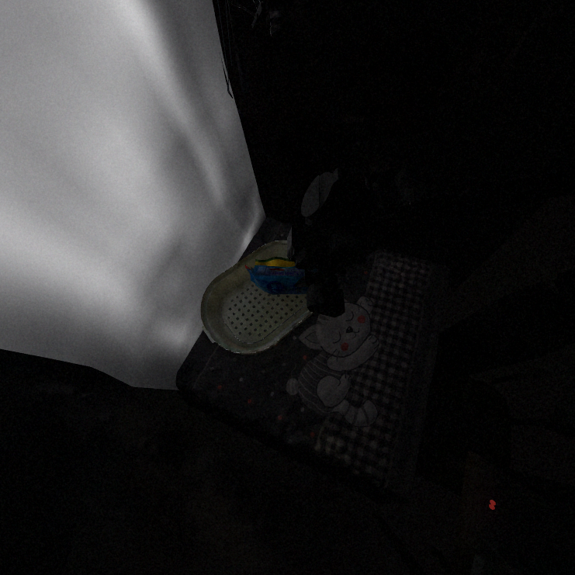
Question: What is the distance between the camera and the spot at pixel (196, 376)?
Answer: 52.8 cm or so.

Question: What's the z-distance of the spot at pixel (277, 368) from the camera?
Answer: The camera is 52.6 cm from the spot at pixel (277, 368).

Question: Tell me if the blue package at (281, 281) is beyond 100 cm from the camera.
Answer: No

Question: So how far away from us is the spot at pixel (369, 233) in this picture?
Answer: It's about 31.4 cm away.

Question: Can you tell me whether the spot at pixel (251, 313) or the spot at pixel (445, 161) is closer to the camera?
Answer: It looks like the spot at pixel (445, 161) is nearer.

Question: Which object, the spot at pixel (405, 241) or the spot at pixel (251, 313), has more distance to the camera?
Answer: The more distant is the spot at pixel (251, 313).

